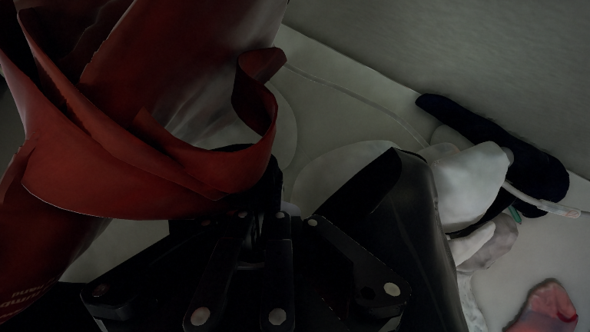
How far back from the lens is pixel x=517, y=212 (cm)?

33.7 cm

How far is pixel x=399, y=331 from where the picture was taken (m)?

0.126 m

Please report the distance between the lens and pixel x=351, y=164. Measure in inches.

10.5 in

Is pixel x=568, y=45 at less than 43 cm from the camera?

yes

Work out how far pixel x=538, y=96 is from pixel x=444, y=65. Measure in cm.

9.4 cm

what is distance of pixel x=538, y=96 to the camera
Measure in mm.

242 mm

